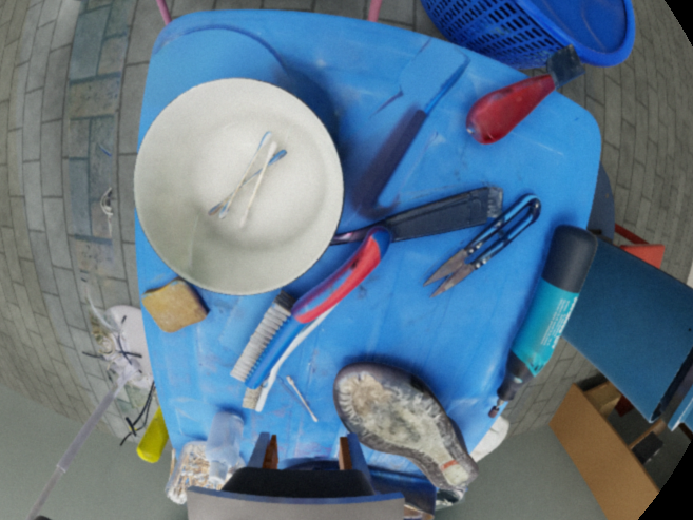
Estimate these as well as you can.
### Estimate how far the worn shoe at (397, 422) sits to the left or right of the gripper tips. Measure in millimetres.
right by 74 millimetres

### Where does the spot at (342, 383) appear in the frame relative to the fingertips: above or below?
above

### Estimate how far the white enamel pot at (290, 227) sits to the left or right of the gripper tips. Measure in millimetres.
left by 14 millimetres

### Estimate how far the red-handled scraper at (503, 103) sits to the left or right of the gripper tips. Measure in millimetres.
right by 130 millimetres

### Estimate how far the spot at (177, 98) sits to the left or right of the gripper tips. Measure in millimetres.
left by 65 millimetres

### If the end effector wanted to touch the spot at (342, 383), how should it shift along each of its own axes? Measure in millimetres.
right by 25 millimetres, down by 28 millimetres and forward by 117 millimetres

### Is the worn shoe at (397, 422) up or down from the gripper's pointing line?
down

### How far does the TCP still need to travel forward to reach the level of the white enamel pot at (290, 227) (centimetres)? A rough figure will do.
approximately 10 centimetres

